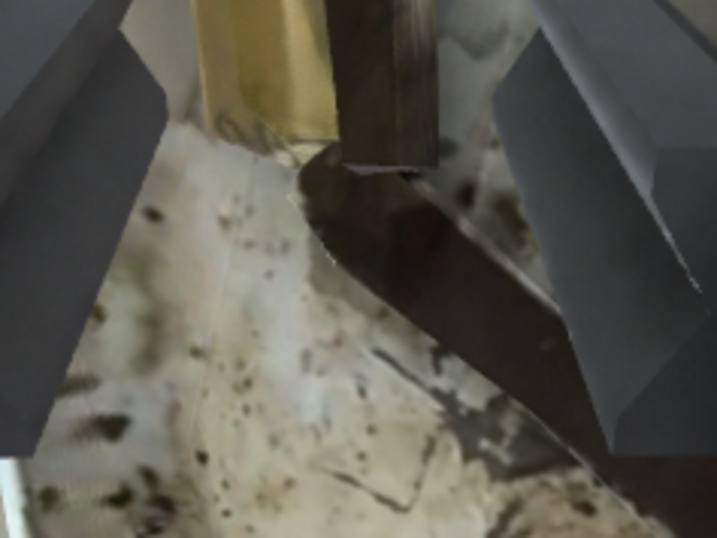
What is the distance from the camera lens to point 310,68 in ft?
0.39

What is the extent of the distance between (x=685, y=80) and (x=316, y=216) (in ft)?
0.26

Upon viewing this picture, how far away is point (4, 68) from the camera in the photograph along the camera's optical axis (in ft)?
0.21

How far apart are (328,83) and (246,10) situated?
14mm

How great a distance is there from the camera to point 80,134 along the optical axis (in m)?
0.09

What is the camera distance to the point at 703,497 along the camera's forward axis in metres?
0.14

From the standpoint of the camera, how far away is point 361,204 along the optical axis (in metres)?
0.14

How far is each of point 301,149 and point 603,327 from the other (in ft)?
0.23

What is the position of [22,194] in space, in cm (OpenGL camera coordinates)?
(-2.5, 0.6, -7.3)

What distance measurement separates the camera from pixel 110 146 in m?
0.09

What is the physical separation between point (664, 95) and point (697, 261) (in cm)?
1.0

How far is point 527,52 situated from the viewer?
0.10 meters

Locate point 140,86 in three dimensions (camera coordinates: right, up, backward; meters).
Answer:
(-0.023, 0.019, -0.103)

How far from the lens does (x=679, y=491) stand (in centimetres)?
14.4

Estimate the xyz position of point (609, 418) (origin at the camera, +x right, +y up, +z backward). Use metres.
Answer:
(0.016, -0.009, -0.064)

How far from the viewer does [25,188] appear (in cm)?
7.3
